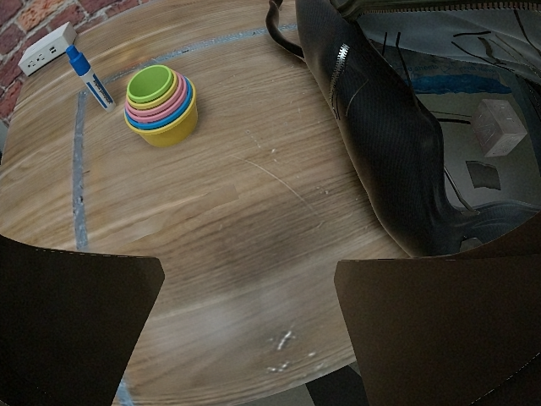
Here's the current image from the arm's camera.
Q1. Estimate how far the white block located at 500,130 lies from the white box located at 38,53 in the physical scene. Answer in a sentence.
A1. The white box located at 38,53 and the white block located at 500,130 are 80.2 cm apart.

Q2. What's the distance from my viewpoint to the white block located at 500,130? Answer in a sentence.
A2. From where the picture was taken, the white block located at 500,130 is about 18.2 cm away.

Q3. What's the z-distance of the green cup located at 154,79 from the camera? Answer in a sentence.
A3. Seen from the camera, the green cup located at 154,79 lies at a depth of 23.0 cm.

